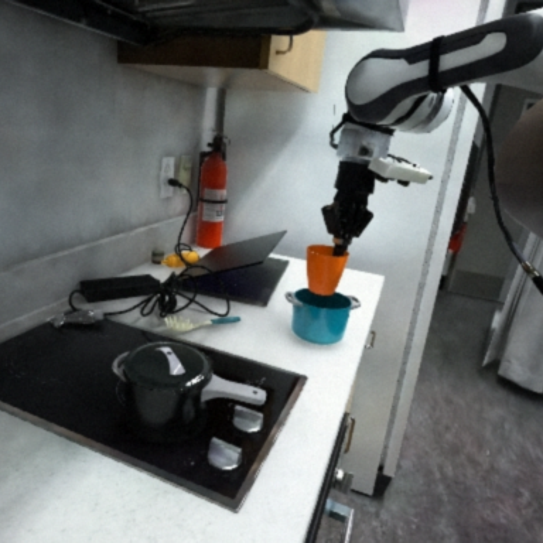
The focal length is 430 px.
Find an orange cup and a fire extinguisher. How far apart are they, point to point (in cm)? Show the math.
Orange cup: pixel (327, 270), depth ≈ 77.8 cm
Fire extinguisher: pixel (207, 195), depth ≈ 135.7 cm
Difference across the image ≈ 34.3 cm
Depth difference = 135.7 - 77.8 = 57.9 cm
Straight-line distance = sqrt(difference across the image^2 + depth difference^2) = sqrt(34.3^2 + 57.9^2) = 67.3 cm
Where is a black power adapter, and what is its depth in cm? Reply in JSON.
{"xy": [129, 289], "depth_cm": 96.2}
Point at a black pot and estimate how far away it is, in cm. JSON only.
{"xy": [157, 407], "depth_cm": 51.6}
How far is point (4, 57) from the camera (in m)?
0.714
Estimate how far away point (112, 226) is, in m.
1.068
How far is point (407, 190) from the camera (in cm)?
128.8
